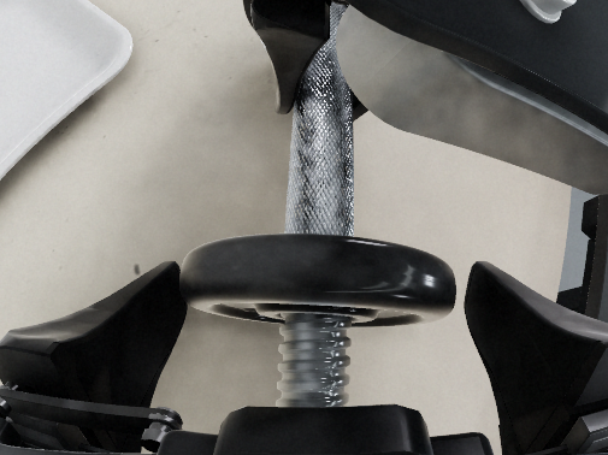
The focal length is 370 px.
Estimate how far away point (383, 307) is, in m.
0.09
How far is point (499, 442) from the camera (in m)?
0.17
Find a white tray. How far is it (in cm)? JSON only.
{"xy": [47, 53], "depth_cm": 17.7}
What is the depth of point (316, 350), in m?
0.11
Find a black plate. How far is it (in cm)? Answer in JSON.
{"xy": [210, 277], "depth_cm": 8.9}
